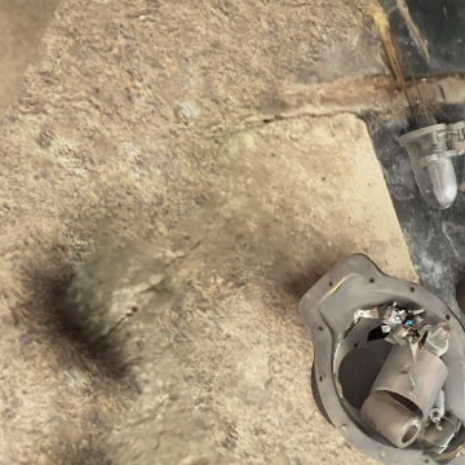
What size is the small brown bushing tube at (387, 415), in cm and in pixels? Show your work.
Actual size ~ 11.4 cm
Opposite edges: (365, 399), (416, 437)
Size in pixels = sqrt((416 - 365)**2 + (437 - 399)**2) = 64 px
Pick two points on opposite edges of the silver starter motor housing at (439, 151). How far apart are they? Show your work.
Actual size ~ 16.5 cm
Opposite edges: (430, 125), (455, 198)
Size in pixels = sqrt((455 - 430)**2 + (198 - 125)**2) = 77 px
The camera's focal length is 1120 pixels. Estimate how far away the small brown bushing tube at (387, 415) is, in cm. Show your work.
Depth = focal length * actual size / size in pixels = 1120 * 11.4 / 64 = 199.5 cm
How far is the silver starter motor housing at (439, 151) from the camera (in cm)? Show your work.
Depth = focal length * actual size / size in pixels = 1120 * 16.5 / 77 = 240.0 cm
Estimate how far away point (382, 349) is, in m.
2.192
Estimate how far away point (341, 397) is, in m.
2.027
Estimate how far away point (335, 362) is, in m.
2.106
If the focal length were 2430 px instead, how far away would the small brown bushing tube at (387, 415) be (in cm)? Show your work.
Depth = focal length * actual size / size in pixels = 2430 * 11.4 / 64 = 432.8 cm
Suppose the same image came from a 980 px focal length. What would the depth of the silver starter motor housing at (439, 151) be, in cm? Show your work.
Depth = focal length * actual size / size in pixels = 980 * 16.5 / 77 = 210.0 cm
